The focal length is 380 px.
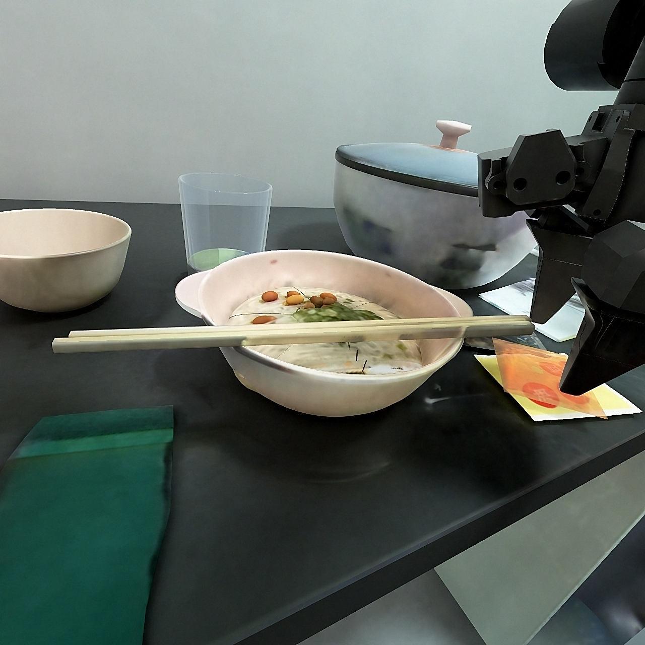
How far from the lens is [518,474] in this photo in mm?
204

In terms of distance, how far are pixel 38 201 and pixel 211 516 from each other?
1.673 ft

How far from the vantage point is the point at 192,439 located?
0.640 feet

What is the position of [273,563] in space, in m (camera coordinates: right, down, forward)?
(-0.019, 0.094, 0.149)

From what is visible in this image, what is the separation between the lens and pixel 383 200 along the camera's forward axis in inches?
13.96

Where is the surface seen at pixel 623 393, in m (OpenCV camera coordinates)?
(0.227, 0.053, 0.287)

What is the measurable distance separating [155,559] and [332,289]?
211 millimetres

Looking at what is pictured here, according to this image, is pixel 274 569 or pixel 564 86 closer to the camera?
pixel 274 569

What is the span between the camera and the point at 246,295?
0.27 metres

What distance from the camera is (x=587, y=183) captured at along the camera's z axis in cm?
19.0

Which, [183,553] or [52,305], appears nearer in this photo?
[183,553]

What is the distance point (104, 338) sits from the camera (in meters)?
0.16

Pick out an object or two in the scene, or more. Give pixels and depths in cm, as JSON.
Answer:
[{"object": "wooden chopstick", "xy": [420, 333], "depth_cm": 19.9}, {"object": "small pale bowl", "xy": [75, 256], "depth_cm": 24.2}, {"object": "orange packet", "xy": [527, 374], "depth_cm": 26.2}, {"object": "glass pot lid", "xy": [433, 166], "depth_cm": 34.2}]

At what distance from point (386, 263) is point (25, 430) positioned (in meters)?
0.32

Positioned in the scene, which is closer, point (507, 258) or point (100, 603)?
point (100, 603)

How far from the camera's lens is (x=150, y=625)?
0.13 metres

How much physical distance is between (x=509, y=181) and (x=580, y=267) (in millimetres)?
136

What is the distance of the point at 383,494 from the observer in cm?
18.3
